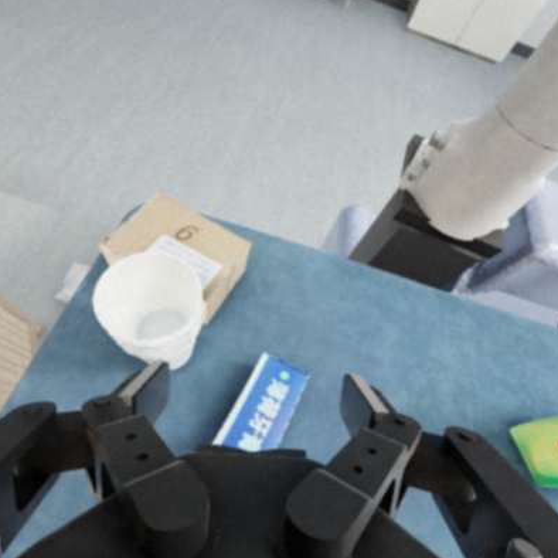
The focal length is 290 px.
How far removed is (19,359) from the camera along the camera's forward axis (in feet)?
2.533

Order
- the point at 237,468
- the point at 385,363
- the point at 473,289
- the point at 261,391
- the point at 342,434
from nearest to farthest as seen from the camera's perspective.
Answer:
the point at 237,468, the point at 261,391, the point at 342,434, the point at 385,363, the point at 473,289

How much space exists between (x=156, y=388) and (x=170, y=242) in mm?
209

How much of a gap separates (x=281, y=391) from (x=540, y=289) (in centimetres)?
55.4

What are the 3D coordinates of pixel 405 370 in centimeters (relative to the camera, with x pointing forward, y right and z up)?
(35.0, 15.4, -11.6)

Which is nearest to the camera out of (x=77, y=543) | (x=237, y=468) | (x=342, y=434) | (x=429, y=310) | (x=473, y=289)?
(x=77, y=543)

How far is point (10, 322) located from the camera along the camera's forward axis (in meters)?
0.799

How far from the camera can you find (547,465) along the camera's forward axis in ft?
0.984

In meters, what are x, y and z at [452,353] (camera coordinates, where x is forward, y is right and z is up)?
(0.377, 0.224, -0.101)

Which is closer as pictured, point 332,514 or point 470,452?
point 332,514

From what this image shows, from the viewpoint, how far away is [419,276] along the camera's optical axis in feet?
1.809

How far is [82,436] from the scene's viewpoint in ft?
0.274

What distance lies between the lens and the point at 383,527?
55mm

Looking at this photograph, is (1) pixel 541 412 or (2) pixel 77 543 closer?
(2) pixel 77 543

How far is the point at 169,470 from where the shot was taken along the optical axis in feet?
0.181

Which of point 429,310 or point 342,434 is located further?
point 429,310

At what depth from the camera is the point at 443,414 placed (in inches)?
13.04

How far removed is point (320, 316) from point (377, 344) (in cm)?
7.9

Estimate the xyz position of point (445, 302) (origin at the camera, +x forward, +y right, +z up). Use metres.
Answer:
(0.419, 0.234, -0.039)

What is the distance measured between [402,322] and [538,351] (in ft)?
0.671

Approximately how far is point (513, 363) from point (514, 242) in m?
0.253

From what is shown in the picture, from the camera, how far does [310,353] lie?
13.19 inches

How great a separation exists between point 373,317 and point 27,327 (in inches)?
41.55
